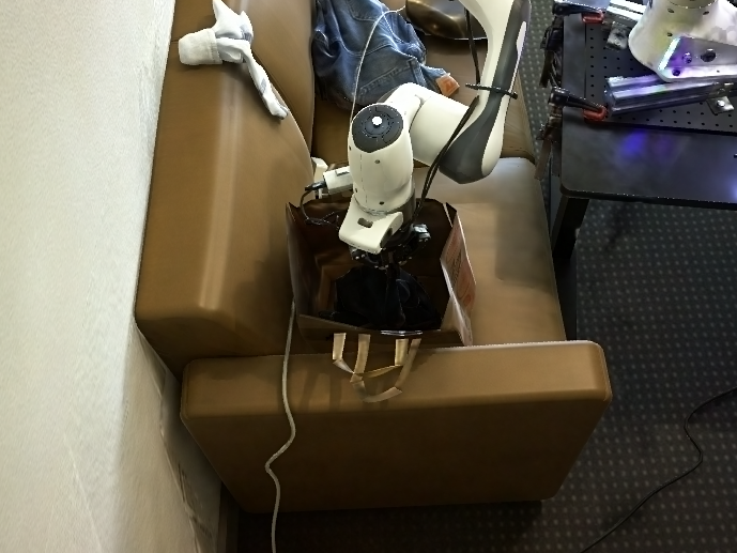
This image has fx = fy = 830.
* **the point at (662,249) depth:** 2.27 m
* **d(the point at (533,8), the point at (631,129)):** 1.37 m
* **shallower of the point at (533,8) and the point at (283,313):** the point at (283,313)
* **distance camera to the point at (552,383):** 1.34 m
* **the point at (704,239) camera distance:** 2.28 m
